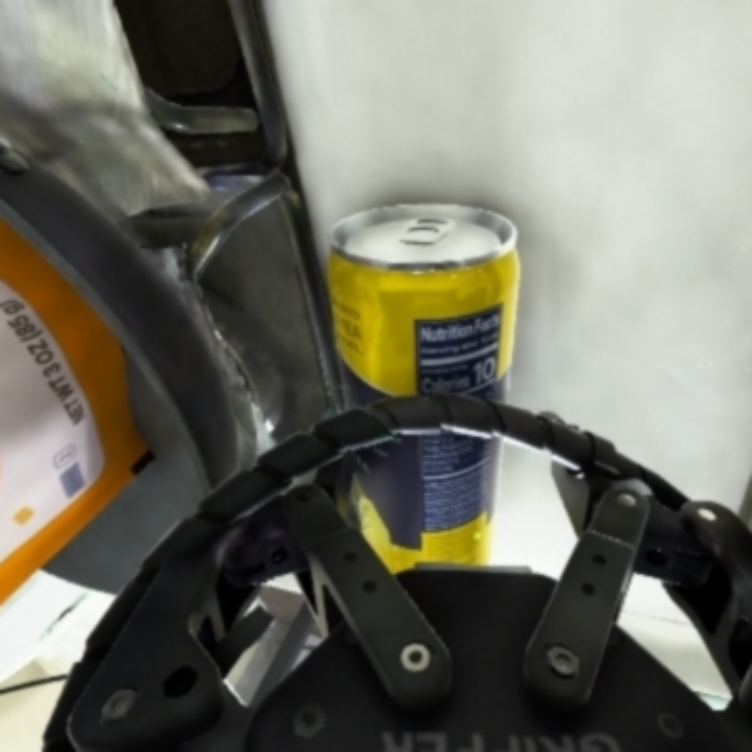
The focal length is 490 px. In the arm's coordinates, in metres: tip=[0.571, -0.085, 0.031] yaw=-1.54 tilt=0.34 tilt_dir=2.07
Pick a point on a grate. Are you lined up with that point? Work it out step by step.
Grate: at (237, 209)
Going straight down, the gripper lands at: (467, 395)
Error right in the image ≈ -0.074 m
Error up in the image ≈ 0.077 m
Image right, in the arm's axes = (cos(yaw), sin(yaw)) = (cos(-1.54), sin(-1.54)) = (0.031, -1.000)
Image up, in the arm's axes = (-sin(yaw), cos(yaw)) = (1.000, 0.031)
Move = error right * image right + error up * image up = -0.074 * (0.031, -1.000) + 0.077 * (1.000, 0.031) = (0.075, 0.076) m
New position = tip + move = (0.571, -0.085) + (0.075, 0.076) = (0.646, -0.009) m
Distance to move = sqrt(0.075^2 + 0.076^2) = 0.107 m
Lined up (within 0.02 m)? 0.107 >= 0.02, so no
